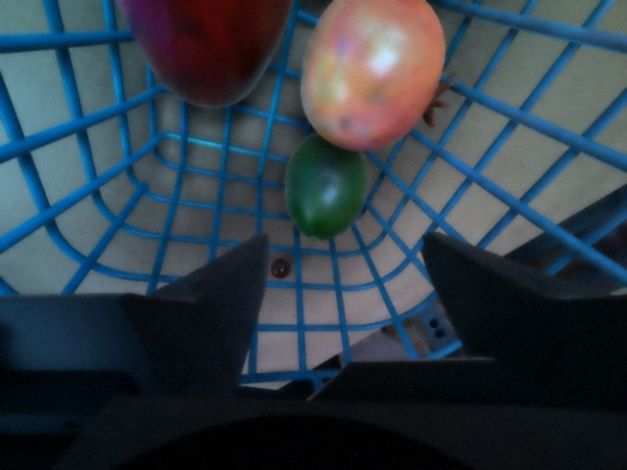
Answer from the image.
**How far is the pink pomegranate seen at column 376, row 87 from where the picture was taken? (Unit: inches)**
4.6

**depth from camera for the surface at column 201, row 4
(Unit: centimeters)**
8.9

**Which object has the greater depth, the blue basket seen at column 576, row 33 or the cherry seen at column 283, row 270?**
cherry

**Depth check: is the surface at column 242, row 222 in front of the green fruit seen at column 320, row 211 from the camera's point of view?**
no

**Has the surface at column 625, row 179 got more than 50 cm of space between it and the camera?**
no

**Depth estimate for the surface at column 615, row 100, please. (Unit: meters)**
0.095

